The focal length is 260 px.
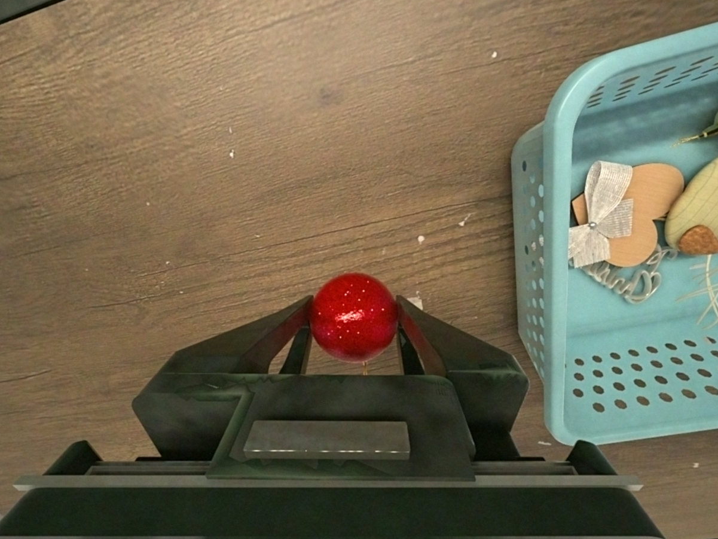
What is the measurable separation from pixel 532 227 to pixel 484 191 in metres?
0.049

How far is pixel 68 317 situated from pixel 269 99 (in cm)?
27.5

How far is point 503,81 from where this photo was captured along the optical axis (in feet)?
0.555

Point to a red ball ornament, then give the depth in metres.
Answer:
(343,302), 0.113 metres

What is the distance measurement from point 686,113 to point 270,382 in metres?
0.293

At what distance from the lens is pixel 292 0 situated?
0.521 ft

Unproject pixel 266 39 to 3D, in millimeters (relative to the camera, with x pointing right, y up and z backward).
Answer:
(-58, 147, -166)

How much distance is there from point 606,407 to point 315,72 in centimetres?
30.3

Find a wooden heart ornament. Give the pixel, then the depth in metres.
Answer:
[654,191], 0.183 metres

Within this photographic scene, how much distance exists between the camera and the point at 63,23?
0.168 meters

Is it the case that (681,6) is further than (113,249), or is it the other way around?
(113,249)

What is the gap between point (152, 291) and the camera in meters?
0.238

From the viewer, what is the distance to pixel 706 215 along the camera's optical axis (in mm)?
176

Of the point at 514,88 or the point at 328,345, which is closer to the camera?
the point at 328,345

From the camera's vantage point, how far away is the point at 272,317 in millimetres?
97

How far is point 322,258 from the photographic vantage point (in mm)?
220

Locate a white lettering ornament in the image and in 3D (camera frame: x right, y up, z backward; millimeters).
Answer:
[611, 282], at (209, -10, -212)

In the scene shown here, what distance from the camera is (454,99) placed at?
174 millimetres

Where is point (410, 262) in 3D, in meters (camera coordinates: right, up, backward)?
(0.044, 0.006, -0.219)

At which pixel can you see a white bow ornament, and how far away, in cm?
(610, 223), 18.6 cm

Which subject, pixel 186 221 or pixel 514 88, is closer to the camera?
pixel 514 88
